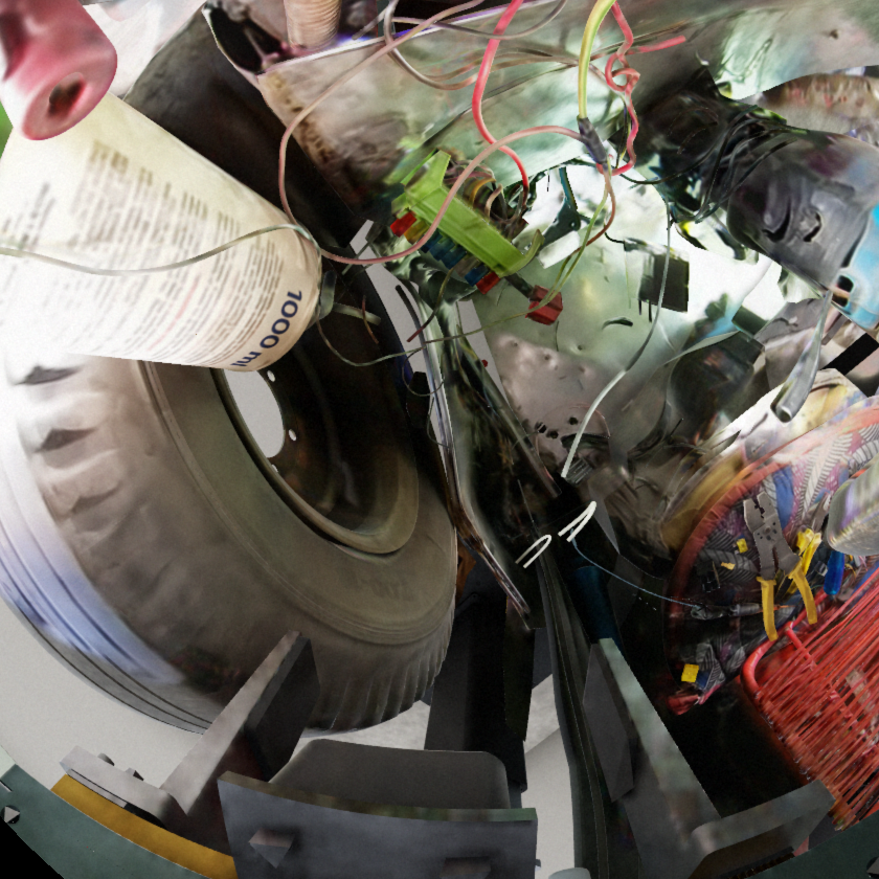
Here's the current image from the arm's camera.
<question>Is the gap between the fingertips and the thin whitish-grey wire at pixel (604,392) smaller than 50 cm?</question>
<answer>yes</answer>
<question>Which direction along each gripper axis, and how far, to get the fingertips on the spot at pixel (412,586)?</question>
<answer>left by 5 cm, then down by 13 cm, then forward by 28 cm</answer>
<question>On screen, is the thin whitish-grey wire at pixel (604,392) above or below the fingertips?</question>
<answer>above</answer>
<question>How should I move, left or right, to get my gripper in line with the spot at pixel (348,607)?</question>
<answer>left</answer>
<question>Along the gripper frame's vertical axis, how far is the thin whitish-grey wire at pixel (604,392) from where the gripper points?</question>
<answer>up by 7 cm</answer>
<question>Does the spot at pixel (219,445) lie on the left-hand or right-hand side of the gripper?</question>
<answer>left</answer>
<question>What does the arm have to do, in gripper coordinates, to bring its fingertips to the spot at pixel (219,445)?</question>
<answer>left by 14 cm, then up by 4 cm, then forward by 12 cm</answer>
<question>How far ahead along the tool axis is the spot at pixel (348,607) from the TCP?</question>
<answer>16 cm</answer>
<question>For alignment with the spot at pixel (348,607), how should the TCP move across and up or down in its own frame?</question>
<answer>left by 8 cm, then down by 8 cm</answer>
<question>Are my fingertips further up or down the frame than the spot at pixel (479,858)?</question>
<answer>up</answer>
